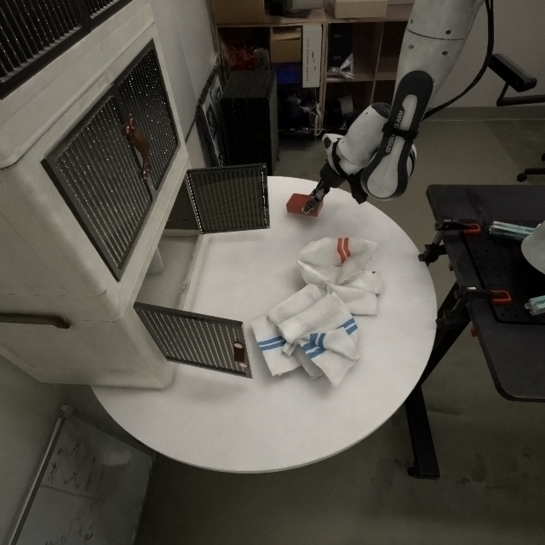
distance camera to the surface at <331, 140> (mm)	862
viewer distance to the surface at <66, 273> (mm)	429
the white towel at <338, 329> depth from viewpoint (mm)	693
